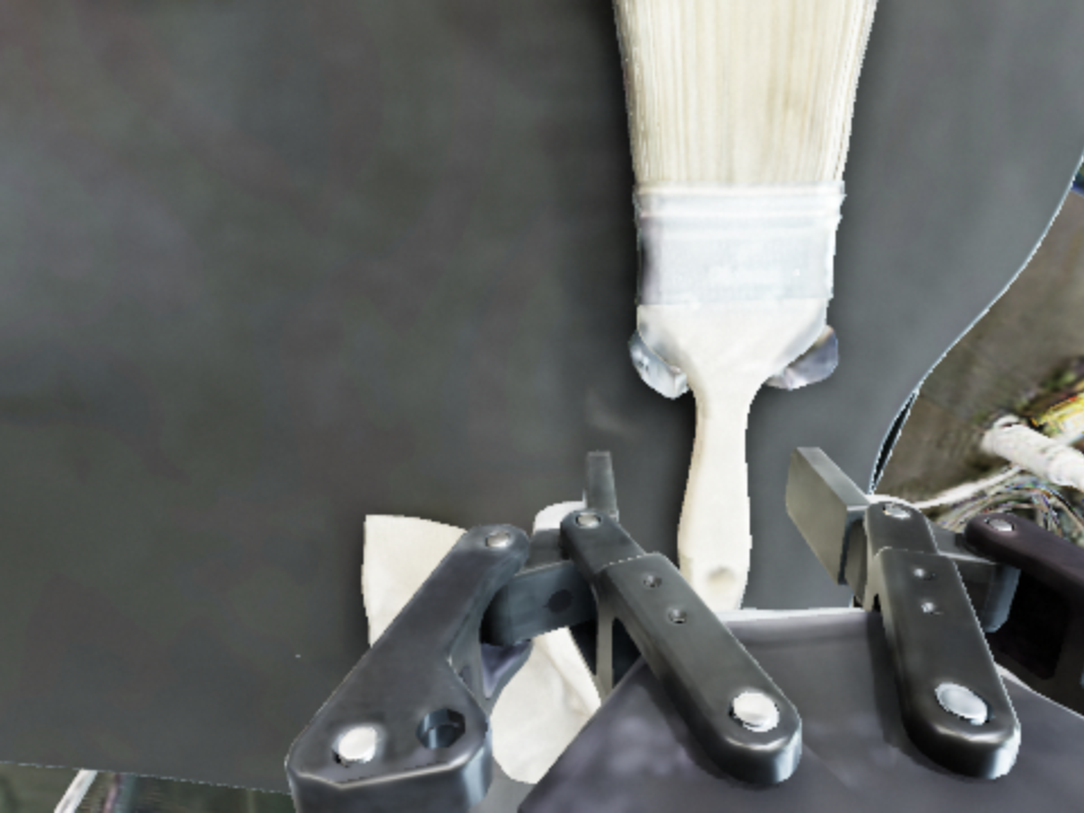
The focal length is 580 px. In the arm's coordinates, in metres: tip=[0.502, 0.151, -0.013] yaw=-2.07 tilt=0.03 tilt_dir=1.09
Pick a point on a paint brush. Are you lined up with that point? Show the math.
Paint brush: at (726, 224)
Spot straight below the gripper: (685, 445)
Error right in the image ≈ 0.007 m
Error up in the image ≈ 0.071 m
Image right, in the arm's axes = (cos(yaw), sin(yaw)) = (cos(-2.07), sin(-2.07)) = (-0.479, -0.878)
Image up, in the arm's axes = (-sin(yaw), cos(yaw)) = (0.878, -0.479)
Move = error right * image right + error up * image up = 0.007 * (-0.479, -0.878) + 0.071 * (0.878, -0.479) = (0.059, -0.040) m
New position = tip + move = (0.502, 0.151) + (0.059, -0.040) = (0.561, 0.111) m
Distance to move = sqrt(0.059^2 + (-0.040)^2) = 0.071 m
Lined up (within 0.02 m)? 0.071 >= 0.02, so no
